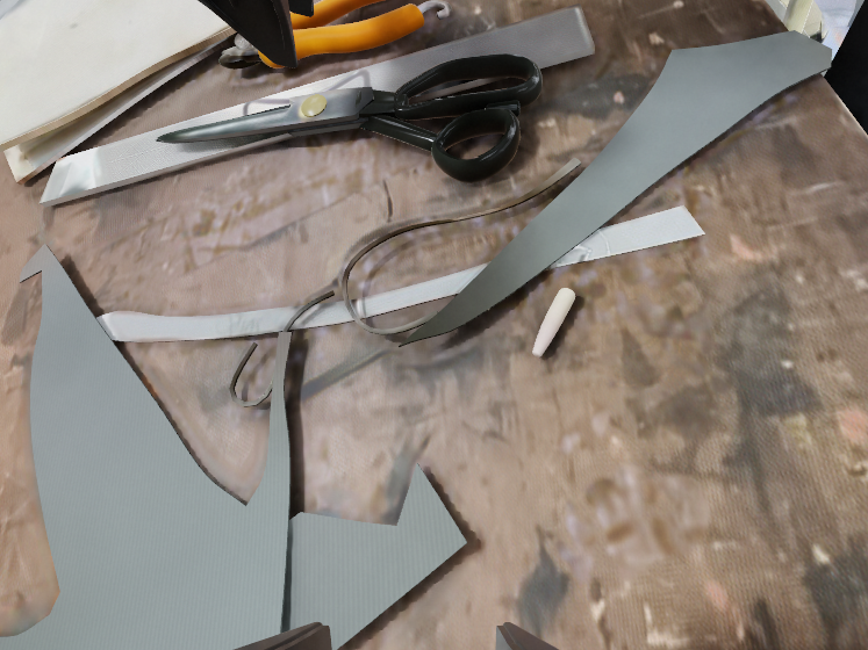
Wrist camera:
left or right from the fingertips to the thin white curved strip @ (x=152, y=325): left
left or right from the fingertips to the white marking chalk @ (x=544, y=338): right
left or right from the fingertips to the orange pliers @ (x=381, y=27): left
